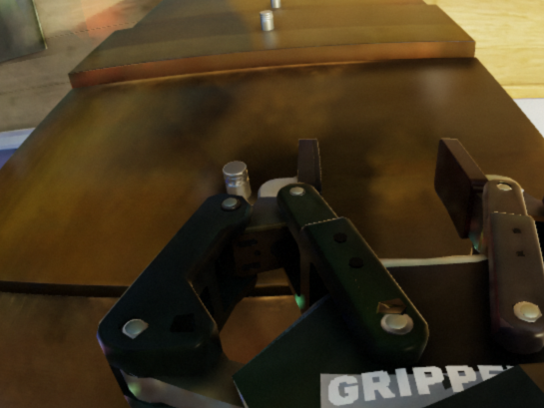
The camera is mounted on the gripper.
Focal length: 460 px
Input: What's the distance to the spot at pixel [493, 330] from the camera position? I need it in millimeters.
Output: I'd say 75 mm.
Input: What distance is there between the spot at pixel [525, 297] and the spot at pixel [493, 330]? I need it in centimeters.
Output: Somewhere around 0.9 cm.
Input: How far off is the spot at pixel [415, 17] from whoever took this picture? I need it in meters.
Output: Roughly 0.385 m from the viewpoint.
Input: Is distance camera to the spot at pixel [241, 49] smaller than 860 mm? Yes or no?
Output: yes
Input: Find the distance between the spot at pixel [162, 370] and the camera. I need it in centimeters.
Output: It's roughly 8.1 cm from the lens.
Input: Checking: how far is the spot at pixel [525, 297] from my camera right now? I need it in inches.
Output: The camera is 3.0 in from the spot at pixel [525, 297].
